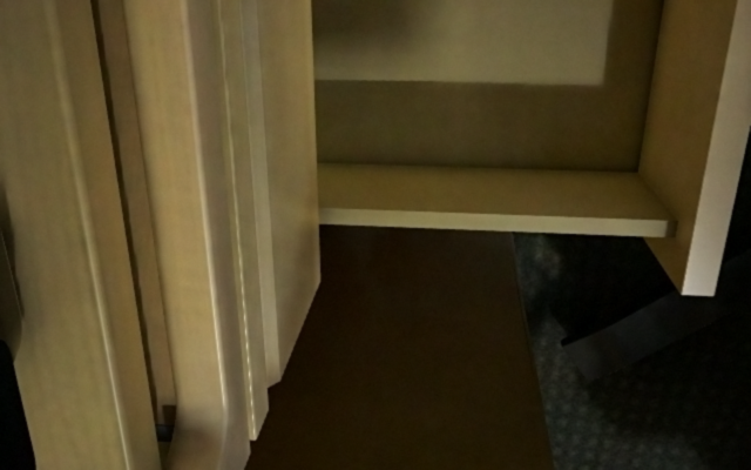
Input: How far laterally do the gripper fingers have to travel to be aligned with the surface at <92, 249>?
A: left: 7.8 centimetres
B: right: 7.8 centimetres
Output: A
Input: How far from the tips of my gripper is the surface at <739, 27>?
A: 33.7 centimetres
B: 22.4 centimetres
Output: A
Input: How big is the gap between the gripper tips and the surface at <697, 188>?
A: 34.7 centimetres
B: 139.9 centimetres
C: 69.7 centimetres
Output: A
Input: how far till the fingertips are even with the surface at <92, 249>
A: 5.5 centimetres
B: 9.3 centimetres
Output: B
